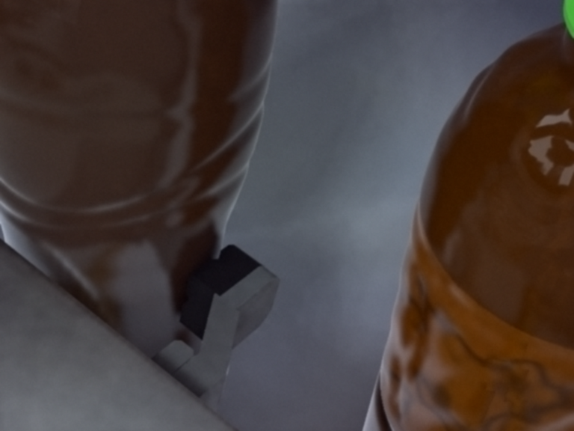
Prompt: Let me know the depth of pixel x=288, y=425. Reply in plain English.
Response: About 0.35 m from the camera.

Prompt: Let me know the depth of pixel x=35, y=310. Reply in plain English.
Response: About 0.23 m from the camera.

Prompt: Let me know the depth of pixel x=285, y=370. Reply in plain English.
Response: About 0.37 m from the camera.

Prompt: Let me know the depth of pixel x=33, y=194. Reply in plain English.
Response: About 0.22 m from the camera.

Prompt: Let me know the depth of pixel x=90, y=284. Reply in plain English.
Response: About 0.25 m from the camera.

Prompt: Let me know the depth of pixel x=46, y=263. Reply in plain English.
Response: About 0.24 m from the camera.

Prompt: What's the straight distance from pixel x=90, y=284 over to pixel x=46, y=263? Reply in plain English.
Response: Around 0.01 m.

